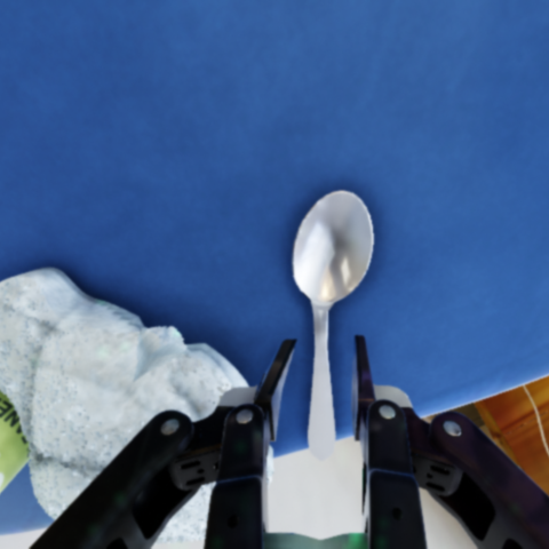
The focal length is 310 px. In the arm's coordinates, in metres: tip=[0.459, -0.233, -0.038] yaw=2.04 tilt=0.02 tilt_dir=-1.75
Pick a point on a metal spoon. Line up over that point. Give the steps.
Metal spoon: pixel (336, 269)
Spot straight below the gripper: (318, 338)
Gap right in the image ≈ 0.008 m
Gap up in the image ≈ 0.033 m
Image right, in the arm's axes = (cos(yaw), sin(yaw)) = (cos(2.04), sin(2.04)) = (-0.452, 0.892)
Image up, in the arm's axes = (-sin(yaw), cos(yaw)) = (-0.892, -0.452)
Move = gap right * image right + gap up * image up = 0.008 * (-0.452, 0.892) + 0.033 * (-0.892, -0.452) = (-0.033, -0.008) m
Goal = tip + move = (0.459, -0.233) + (-0.033, -0.008) = (0.426, -0.241) m
Length of the move = sqrt((-0.033)^2 + (-0.008)^2) = 0.034 m
Lined up already (within 0.02 m)? 0.034 >= 0.02, so no
